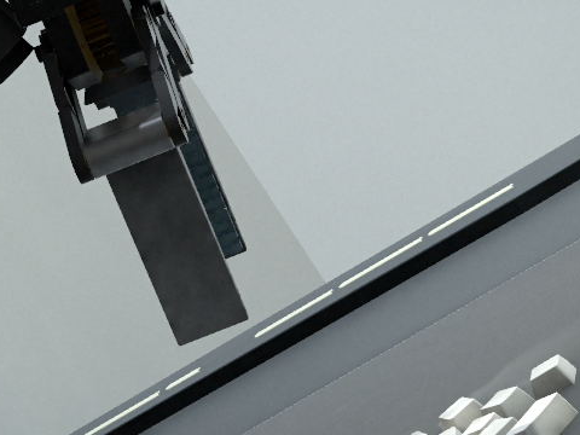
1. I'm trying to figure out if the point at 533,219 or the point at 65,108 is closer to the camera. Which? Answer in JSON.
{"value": "point at 65,108"}
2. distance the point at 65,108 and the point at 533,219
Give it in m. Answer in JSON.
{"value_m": 0.68}
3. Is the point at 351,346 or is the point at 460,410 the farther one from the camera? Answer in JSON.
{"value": "point at 351,346"}
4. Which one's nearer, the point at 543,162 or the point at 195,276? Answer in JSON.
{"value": "point at 195,276"}
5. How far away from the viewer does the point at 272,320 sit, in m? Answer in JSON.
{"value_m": 1.69}
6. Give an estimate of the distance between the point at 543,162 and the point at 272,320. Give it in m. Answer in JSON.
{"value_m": 0.17}
